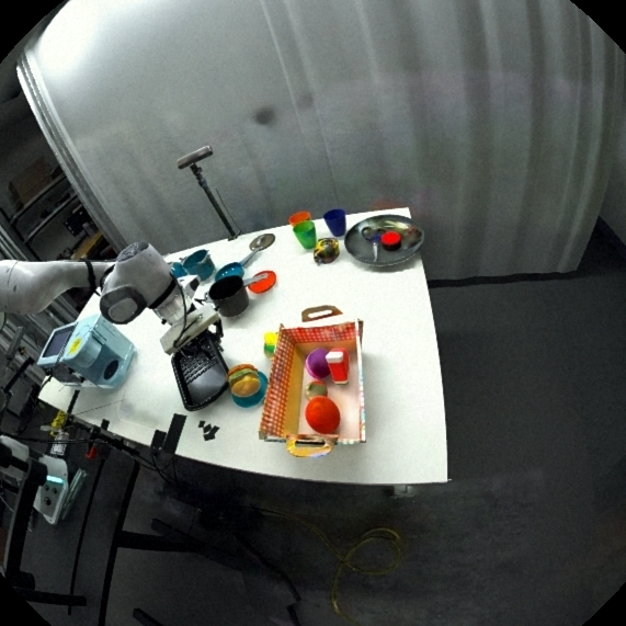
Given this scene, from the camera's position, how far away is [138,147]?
110.3 centimetres

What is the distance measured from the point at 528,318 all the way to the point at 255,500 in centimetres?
178.2

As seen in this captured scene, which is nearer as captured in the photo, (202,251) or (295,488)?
(202,251)

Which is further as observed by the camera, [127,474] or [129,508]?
[129,508]

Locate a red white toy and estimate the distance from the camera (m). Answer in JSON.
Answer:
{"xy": [340, 357], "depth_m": 0.487}

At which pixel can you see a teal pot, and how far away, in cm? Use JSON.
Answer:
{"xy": [189, 262], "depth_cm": 103.4}

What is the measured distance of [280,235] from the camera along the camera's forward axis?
107.1cm

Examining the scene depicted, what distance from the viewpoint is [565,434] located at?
84.7 centimetres

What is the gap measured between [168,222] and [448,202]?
1.57 m

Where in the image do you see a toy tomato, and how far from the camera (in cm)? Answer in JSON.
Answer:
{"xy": [326, 414], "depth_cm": 46.7}

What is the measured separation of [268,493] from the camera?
3.714 feet

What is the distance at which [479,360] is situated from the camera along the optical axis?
1.26 metres

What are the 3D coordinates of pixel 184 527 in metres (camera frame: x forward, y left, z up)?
(1.069, 0.689, -1.138)

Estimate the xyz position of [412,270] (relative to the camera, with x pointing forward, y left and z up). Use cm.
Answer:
(74.7, -28.0, 12.1)

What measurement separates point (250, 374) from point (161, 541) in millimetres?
979

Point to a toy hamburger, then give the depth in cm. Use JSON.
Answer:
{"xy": [245, 373], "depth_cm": 59.3}

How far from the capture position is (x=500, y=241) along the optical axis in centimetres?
129.4

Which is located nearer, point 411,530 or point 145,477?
point 411,530

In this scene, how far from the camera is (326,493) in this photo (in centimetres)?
107.2

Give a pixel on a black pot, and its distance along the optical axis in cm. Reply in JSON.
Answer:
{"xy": [222, 293], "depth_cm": 85.5}

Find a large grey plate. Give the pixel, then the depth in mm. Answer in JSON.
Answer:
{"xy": [402, 228], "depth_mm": 875}

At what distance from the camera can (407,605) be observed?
628 mm

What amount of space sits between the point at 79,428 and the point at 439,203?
5.940ft
